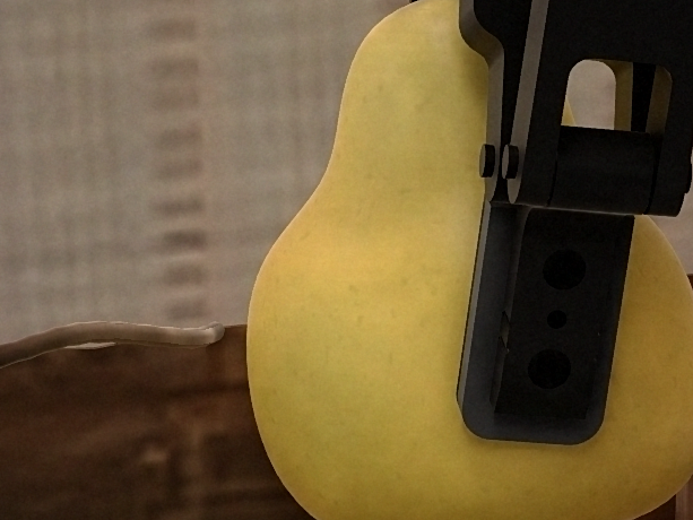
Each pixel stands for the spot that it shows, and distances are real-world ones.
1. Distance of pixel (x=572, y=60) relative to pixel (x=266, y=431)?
4.2 inches
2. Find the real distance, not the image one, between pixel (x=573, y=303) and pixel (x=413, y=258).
1.3 inches
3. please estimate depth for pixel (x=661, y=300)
26.5 inches
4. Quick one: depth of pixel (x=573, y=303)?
25.2 inches
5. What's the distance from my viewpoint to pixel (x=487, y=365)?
25.6 inches
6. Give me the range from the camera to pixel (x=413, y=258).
26.1 inches
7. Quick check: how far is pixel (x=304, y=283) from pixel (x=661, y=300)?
2.2 inches
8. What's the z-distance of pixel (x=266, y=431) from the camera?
27.0 inches
